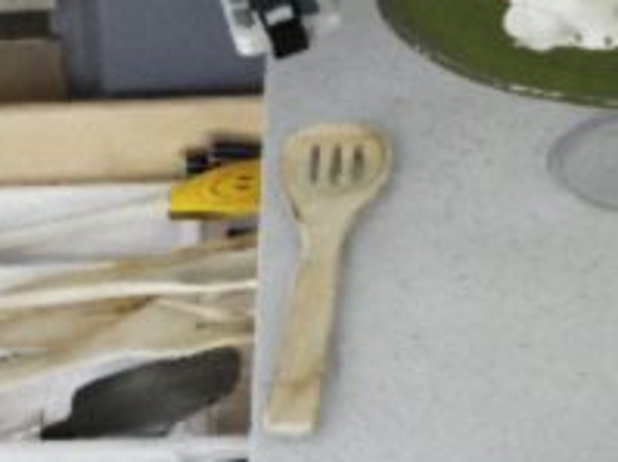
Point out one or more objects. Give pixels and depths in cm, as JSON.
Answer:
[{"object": "black turner", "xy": [197, 386], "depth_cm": 137.0}, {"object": "slotted wooden spoon", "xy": [290, 404], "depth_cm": 115.1}]

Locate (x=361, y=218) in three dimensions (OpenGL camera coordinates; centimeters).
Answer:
(2.7, 0.7, -130.9)

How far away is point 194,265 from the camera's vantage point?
1438mm

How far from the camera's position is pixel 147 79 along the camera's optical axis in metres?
1.616

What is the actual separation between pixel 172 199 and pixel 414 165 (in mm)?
239

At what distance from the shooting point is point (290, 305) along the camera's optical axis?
1222 mm

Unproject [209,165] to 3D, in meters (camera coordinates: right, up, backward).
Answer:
(-0.063, 0.041, -1.591)

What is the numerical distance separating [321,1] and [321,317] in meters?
0.269

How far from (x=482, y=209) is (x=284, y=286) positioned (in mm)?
125

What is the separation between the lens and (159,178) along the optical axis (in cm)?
161.1

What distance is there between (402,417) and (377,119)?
0.951 feet

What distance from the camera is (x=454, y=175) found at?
4.409ft

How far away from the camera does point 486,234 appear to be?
4.232 ft

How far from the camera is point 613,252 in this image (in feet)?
4.164

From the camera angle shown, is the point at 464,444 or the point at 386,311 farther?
the point at 386,311

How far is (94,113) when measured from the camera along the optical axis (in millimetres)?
1587
